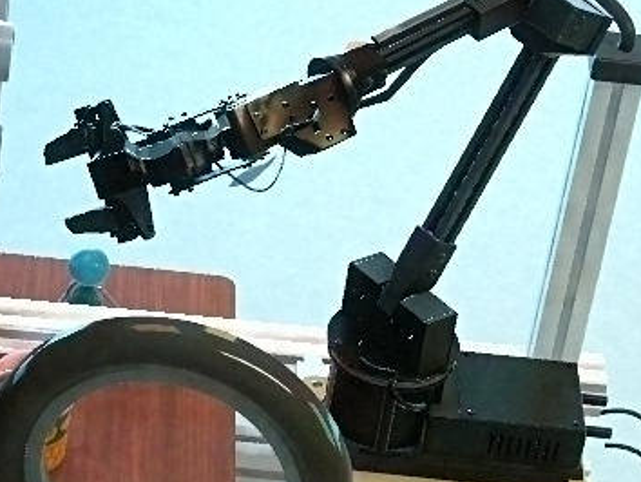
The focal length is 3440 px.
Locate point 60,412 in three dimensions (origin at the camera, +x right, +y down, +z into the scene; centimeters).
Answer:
(-17.0, 11.2, 223.9)

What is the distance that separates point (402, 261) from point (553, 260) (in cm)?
19.2

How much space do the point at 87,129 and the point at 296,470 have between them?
1.008 feet

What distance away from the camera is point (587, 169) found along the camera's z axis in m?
2.619

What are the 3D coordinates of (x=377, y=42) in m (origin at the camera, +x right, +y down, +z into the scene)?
(0.039, -0.136, 2.361)

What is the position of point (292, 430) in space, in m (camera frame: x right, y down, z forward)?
(-0.018, 0.121, 2.202)

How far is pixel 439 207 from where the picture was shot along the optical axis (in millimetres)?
2508

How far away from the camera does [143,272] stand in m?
2.834

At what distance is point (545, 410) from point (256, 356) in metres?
0.426

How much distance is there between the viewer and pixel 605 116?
2.593m

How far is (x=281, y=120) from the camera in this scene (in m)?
2.312

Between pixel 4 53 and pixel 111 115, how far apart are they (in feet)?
0.487

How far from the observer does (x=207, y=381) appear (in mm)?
2200

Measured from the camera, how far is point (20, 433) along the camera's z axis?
2.248 meters

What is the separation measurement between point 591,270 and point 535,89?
237mm

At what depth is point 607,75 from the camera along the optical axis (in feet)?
8.422

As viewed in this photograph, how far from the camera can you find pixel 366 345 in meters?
2.540
